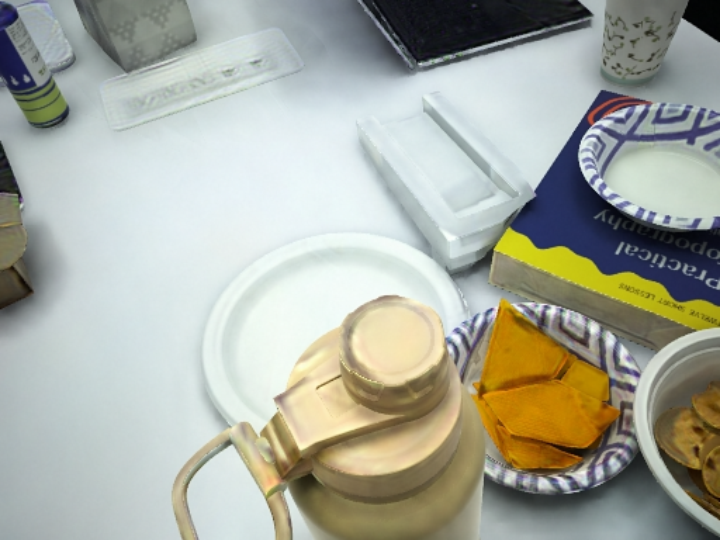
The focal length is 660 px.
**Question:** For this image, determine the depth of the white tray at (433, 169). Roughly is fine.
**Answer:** 64 cm

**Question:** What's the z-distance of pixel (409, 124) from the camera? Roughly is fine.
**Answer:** 71 cm

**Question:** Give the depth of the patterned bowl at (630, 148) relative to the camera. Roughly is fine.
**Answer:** 59 cm

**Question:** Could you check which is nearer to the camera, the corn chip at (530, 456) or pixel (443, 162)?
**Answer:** the corn chip at (530, 456)

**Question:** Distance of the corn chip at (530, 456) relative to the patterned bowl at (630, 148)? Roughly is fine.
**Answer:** 30 cm

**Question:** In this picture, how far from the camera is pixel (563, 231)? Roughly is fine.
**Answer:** 55 cm

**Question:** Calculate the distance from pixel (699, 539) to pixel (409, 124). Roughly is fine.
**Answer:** 46 cm

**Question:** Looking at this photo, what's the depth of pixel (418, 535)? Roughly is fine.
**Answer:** 26 cm

